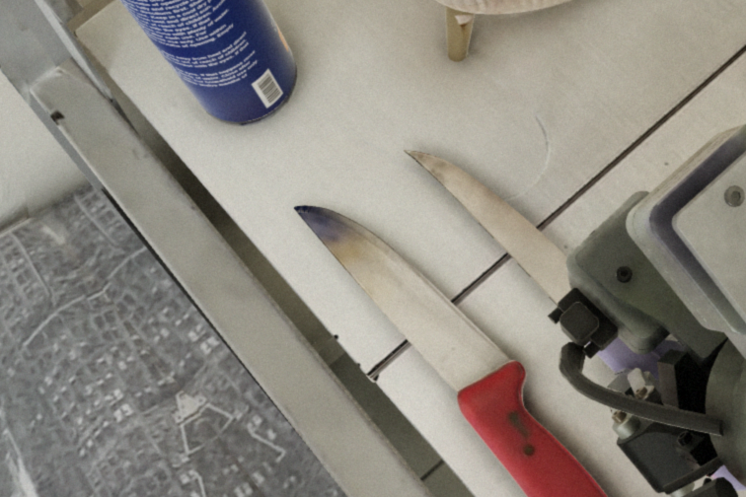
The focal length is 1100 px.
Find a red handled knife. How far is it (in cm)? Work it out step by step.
Position in the image: (499, 377)
Opposite edges: (466, 420), (525, 371)
Size in pixels = √((525 - 466)² + (420 - 371)²) = 77 px
Physical size ≈ 3.7 cm
Depth = focal length · physical size / size in pixels = 1100 · 3.7 / 77 = 52.9 cm
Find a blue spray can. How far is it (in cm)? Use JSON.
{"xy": [196, 35], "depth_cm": 51.0}
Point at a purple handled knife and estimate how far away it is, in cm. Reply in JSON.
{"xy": [482, 204], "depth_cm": 55.7}
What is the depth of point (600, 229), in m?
0.389
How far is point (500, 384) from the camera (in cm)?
52.6
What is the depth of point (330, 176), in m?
0.584
